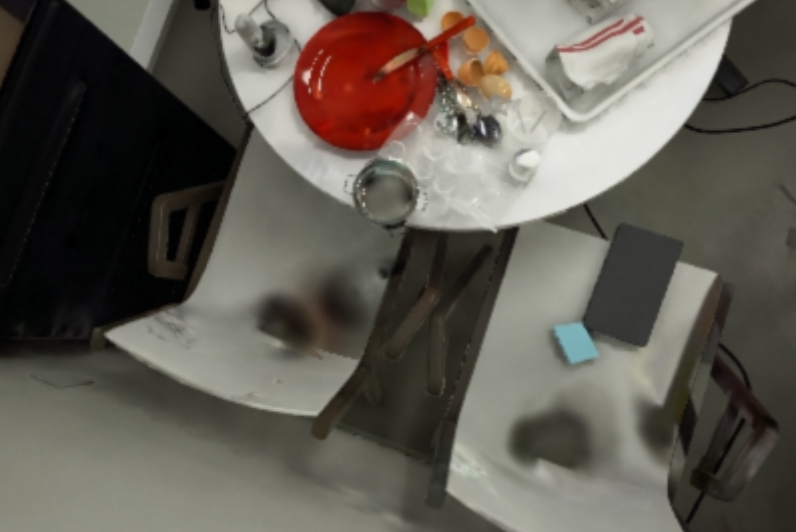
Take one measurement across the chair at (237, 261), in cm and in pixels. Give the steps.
Actual size: about 54.1 cm
Edges: (150, 227), (388, 321)
Apparent size = sqrt((388 - 150)^2 + (321 - 227)^2) = 256 px
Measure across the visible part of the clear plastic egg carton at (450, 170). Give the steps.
Actual size: about 23.0 cm
Edges: (391, 134), (509, 206)
Apparent size = sqrt((509 - 391)^2 + (206 - 134)^2) = 138 px
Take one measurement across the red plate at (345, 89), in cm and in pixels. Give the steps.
Actual size: about 25.8 cm
Edges: (303, 120), (424, 37)
Apparent size = sqrt((424 - 303)^2 + (120 - 37)^2) = 147 px
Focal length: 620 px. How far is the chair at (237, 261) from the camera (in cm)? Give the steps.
Depth = focal length * actual size / apparent size = 620 * 54.1 / 256 = 131.0 cm
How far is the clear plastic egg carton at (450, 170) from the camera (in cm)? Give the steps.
Depth = focal length * actual size / apparent size = 620 * 23.0 / 138 = 103.3 cm
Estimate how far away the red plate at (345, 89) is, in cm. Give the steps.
Depth = focal length * actual size / apparent size = 620 * 25.8 / 147 = 108.8 cm
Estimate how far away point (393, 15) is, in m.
1.12
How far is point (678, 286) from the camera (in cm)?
123.1
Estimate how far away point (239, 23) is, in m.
1.03
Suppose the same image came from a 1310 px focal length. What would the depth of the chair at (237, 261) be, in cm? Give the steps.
Depth = focal length * actual size / apparent size = 1310 * 54.1 / 256 = 276.8 cm
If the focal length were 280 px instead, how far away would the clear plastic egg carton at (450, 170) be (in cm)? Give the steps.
Depth = focal length * actual size / apparent size = 280 * 23.0 / 138 = 46.7 cm
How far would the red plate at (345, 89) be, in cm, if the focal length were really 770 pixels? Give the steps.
Depth = focal length * actual size / apparent size = 770 * 25.8 / 147 = 135.1 cm
